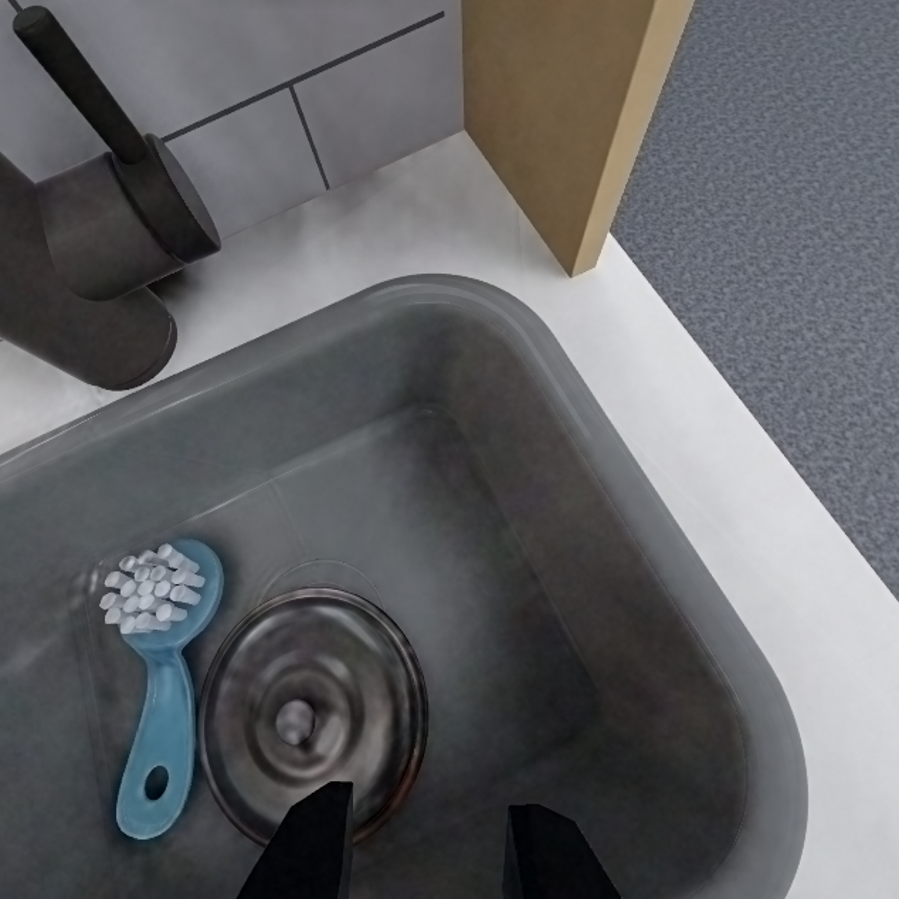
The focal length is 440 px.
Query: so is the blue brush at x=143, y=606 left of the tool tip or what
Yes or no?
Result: Yes
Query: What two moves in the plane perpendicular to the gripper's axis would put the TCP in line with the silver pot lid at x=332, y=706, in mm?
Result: The in-plane displacement from the gripper axis to the silver pot lid at x=332, y=706 amounts to 33 millimeters left and 29 millimeters down.
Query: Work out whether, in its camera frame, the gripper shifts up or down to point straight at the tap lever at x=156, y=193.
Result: Head up to aim at the tap lever at x=156, y=193.
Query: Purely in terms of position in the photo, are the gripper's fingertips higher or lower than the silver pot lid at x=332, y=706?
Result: The gripper's fingertips are lower in the photo.
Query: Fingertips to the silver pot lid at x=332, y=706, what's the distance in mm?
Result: roughly 78 millimeters
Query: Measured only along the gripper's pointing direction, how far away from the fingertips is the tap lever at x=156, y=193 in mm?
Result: 40 millimeters.
